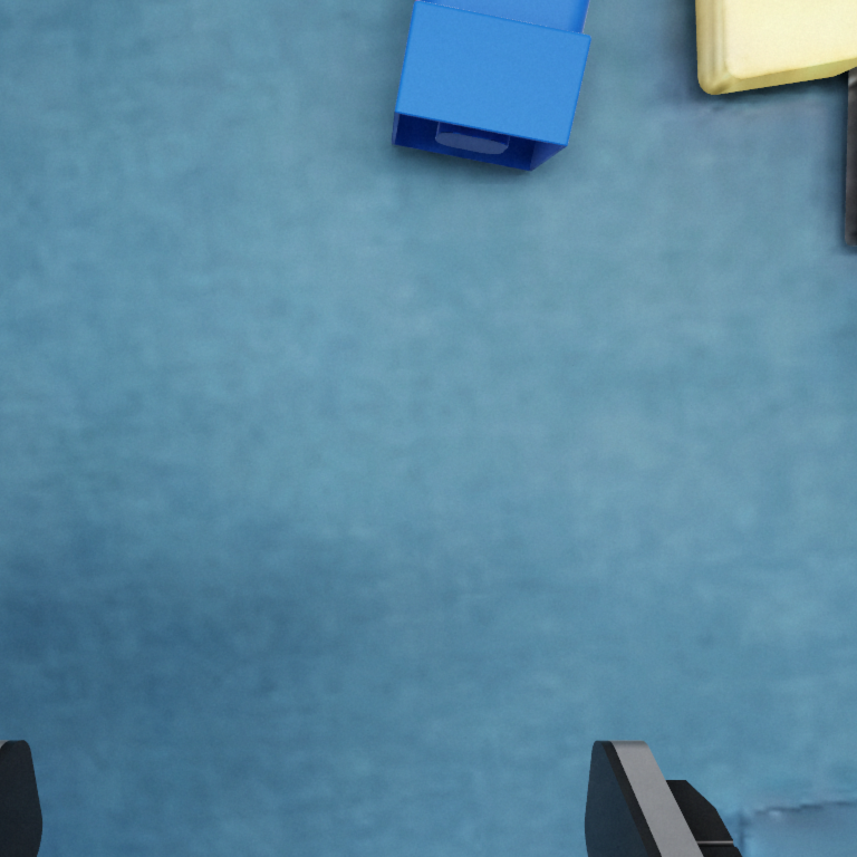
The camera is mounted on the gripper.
how far till the fingertips are even with pixel <93, 373>
[centimeters] A rough figure will do. Leave out the unit.
23
what in-plane offset gets the end effector aligned with pixel <450, 1> in the wrist cam view
[centimeters] A rough figure will do.
right 4, then up 15
Gripper needs to go left or right to reach pixel <782, 647>?
right
What side-to-side motion aligns the claw with pixel <93, 373>, in centimeters? A rough figure will do.
left 12
